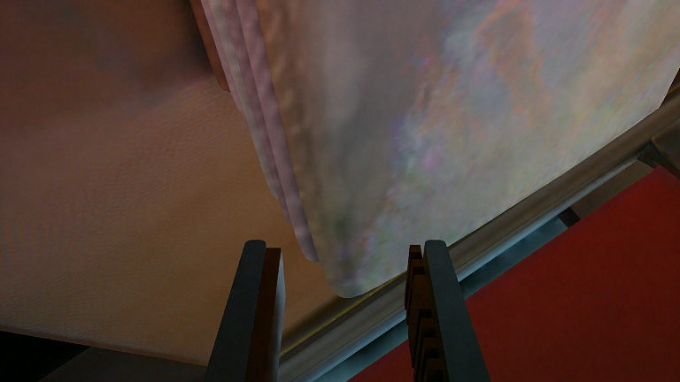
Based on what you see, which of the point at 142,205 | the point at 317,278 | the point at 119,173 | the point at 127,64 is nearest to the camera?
the point at 127,64

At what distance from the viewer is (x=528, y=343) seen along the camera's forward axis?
64.4 cm

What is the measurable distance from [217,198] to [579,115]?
19.8 cm

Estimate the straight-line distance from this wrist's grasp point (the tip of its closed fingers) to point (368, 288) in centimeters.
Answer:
7.7

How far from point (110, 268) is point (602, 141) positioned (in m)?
0.248

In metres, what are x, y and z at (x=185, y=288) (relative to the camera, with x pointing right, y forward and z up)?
(-0.105, 0.383, -0.067)

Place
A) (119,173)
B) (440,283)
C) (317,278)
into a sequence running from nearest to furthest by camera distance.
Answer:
1. (440,283)
2. (119,173)
3. (317,278)

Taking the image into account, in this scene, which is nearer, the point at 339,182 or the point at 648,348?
the point at 339,182

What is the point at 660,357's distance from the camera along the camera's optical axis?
2.031ft

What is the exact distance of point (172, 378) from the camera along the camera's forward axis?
64.7 centimetres

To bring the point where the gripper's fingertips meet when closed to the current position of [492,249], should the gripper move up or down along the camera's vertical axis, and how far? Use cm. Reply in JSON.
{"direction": "down", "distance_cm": 5.3}

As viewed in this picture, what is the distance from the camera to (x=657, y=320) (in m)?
0.633

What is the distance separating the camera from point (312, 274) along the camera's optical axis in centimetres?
52.2

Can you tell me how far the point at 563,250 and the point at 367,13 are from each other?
25.44 inches

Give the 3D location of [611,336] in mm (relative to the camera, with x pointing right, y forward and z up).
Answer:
(305, 634, -164)

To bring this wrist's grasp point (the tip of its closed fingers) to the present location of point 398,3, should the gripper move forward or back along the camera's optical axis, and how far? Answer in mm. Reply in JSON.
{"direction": "back", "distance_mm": 18}

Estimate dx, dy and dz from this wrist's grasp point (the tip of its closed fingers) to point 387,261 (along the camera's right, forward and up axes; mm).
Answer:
(14, 66, -6)

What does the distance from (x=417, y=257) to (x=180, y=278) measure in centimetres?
28.7

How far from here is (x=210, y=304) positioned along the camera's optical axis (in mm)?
434

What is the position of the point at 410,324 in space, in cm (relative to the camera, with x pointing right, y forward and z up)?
(1.3, 10.6, -2.5)

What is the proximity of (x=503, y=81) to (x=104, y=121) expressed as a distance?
151mm

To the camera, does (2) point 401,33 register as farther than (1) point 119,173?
No

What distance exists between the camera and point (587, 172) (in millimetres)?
668

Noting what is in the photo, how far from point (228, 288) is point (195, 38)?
0.261m

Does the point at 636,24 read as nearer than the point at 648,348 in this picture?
Yes

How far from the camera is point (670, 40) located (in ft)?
0.551

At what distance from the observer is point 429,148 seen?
14.3 cm
